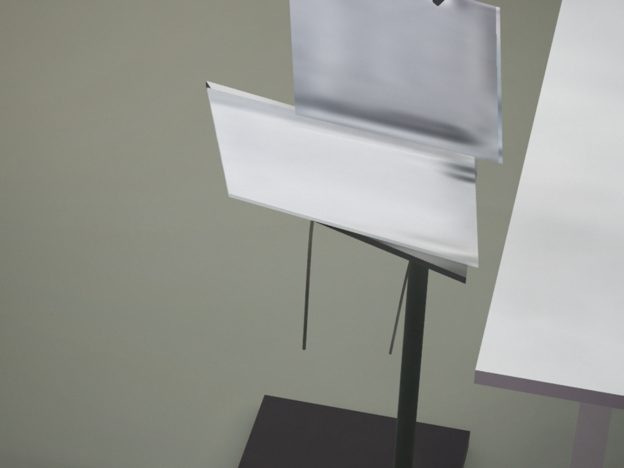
Seen from the camera, the laptop near x=373, y=167 lies at a depth of eleven feet.
The real-world distance between the laptop near x=373, y=167 and the screen stand near x=416, y=443 is approximately three feet.
The spot at pixel x=368, y=102 lies at roughly twelve feet from the camera.
Of the spot at pixel x=306, y=188 and the screen stand near x=416, y=443, the more distant from the viewpoint is the screen stand near x=416, y=443.
In camera coordinates, the spot at pixel x=267, y=107 has a depth of twelve feet.
